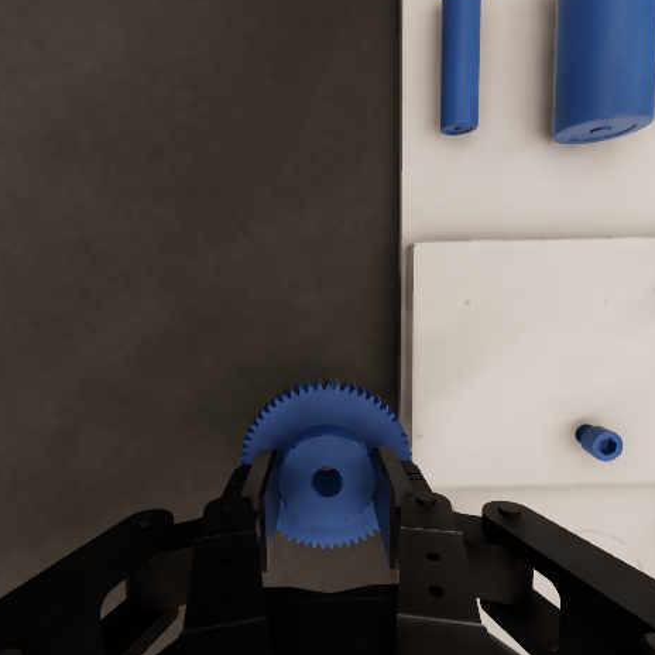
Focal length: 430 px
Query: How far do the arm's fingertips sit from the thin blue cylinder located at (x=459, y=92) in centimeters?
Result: The gap is 15.4 cm.
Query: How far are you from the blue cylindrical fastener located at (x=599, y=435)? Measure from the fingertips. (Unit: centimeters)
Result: The gap is 11.2 cm.
